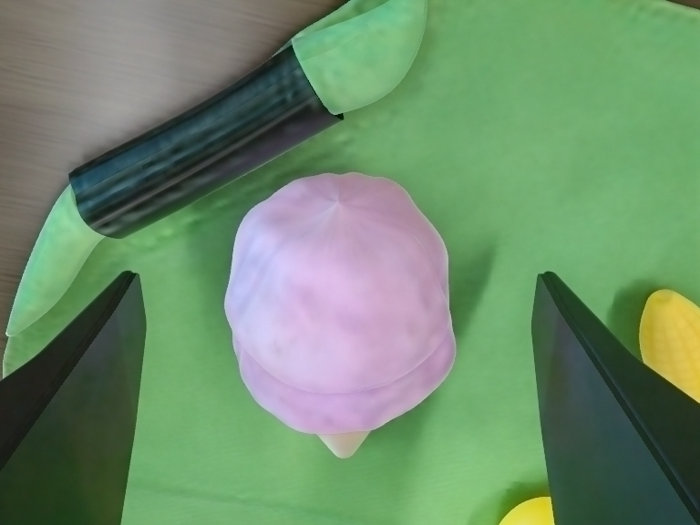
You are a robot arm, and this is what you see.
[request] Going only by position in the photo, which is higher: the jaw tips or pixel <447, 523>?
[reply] The jaw tips.
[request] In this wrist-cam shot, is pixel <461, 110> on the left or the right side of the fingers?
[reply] right
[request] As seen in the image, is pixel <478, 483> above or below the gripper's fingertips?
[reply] Below.
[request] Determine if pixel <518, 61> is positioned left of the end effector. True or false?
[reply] False.
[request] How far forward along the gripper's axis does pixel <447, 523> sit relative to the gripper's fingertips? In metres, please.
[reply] 0.032
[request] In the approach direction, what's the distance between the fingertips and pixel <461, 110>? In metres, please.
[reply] 0.011
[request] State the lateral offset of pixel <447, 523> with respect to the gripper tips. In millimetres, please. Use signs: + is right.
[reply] +29
